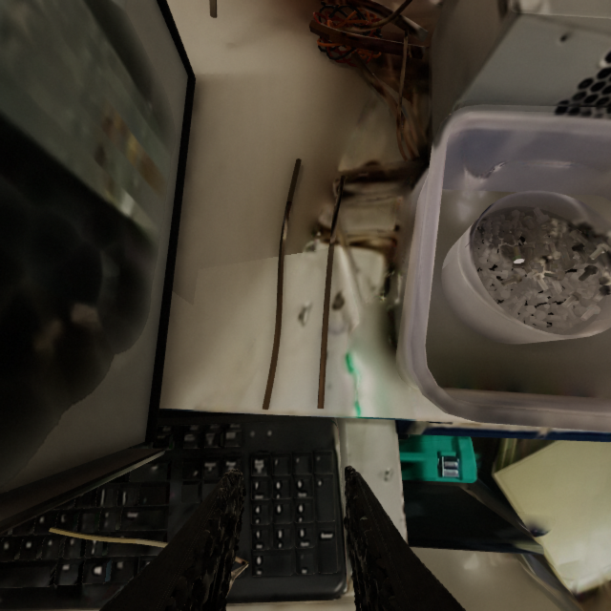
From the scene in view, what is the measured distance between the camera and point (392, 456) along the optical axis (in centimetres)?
27.3

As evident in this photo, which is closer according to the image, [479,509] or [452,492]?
[479,509]

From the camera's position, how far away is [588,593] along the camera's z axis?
1.962ft

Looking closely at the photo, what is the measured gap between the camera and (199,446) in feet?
0.851

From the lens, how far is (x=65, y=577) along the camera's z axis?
0.240 m

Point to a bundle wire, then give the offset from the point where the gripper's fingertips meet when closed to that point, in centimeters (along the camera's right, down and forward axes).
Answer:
(390, 101), offset (8.0, -24.1, 15.3)

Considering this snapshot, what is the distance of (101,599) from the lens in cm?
24.0

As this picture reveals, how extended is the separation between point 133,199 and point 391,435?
29.3 cm

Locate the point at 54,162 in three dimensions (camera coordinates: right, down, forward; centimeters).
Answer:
(-11.0, -6.3, 12.4)

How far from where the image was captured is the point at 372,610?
0.194 ft

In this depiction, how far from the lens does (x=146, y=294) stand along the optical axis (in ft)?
0.622

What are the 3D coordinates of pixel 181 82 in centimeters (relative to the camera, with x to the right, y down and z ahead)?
(-11.0, -19.8, 25.0)

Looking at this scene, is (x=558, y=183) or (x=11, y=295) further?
(x=558, y=183)

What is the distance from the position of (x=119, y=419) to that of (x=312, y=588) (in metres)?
0.221

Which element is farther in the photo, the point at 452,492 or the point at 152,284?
the point at 452,492

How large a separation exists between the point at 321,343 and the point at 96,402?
13.4 centimetres

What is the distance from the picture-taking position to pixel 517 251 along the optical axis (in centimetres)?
17.4

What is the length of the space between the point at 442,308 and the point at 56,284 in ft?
0.739
